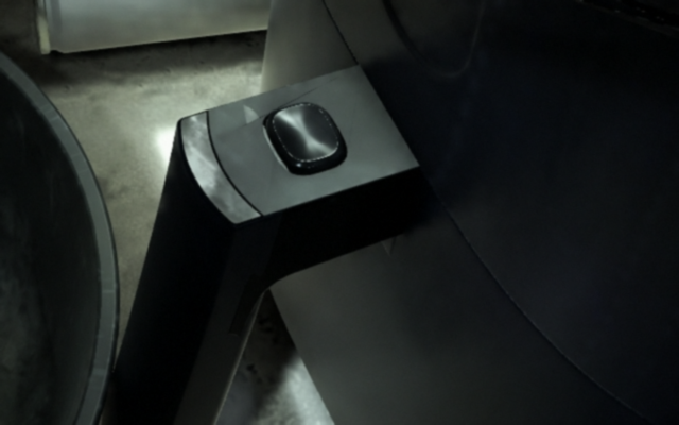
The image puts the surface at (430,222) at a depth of 34.6 cm.
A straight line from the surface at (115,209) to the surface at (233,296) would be 17.9 cm long.
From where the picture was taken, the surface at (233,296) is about 35.0 cm away.
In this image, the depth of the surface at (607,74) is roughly 26.1 cm.
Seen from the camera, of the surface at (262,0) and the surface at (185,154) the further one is the surface at (262,0).
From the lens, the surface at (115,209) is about 52.0 cm away.
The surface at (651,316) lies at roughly 28.8 cm from the camera.
